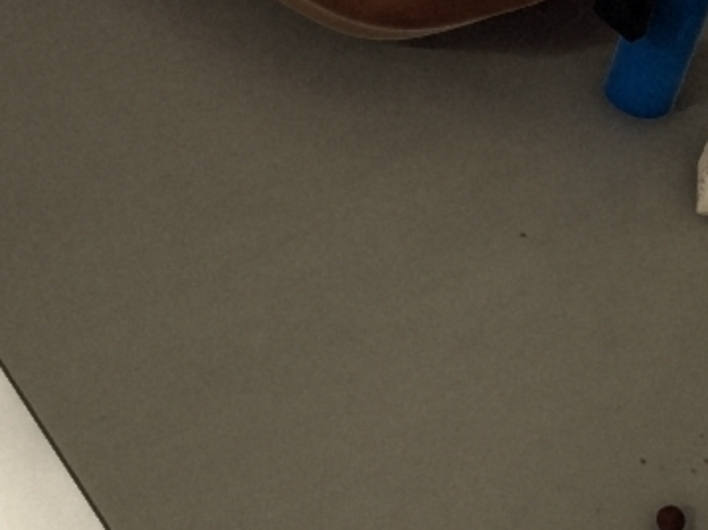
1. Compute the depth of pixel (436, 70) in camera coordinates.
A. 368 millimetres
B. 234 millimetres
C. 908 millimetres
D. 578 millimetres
D.
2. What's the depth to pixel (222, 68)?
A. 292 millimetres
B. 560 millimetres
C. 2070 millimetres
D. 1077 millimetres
B.
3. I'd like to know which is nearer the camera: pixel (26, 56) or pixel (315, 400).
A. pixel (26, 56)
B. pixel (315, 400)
B.
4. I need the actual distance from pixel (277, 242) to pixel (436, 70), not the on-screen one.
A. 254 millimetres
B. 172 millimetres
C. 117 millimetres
C.
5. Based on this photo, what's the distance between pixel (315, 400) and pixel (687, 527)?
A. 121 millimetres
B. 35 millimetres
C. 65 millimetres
A.
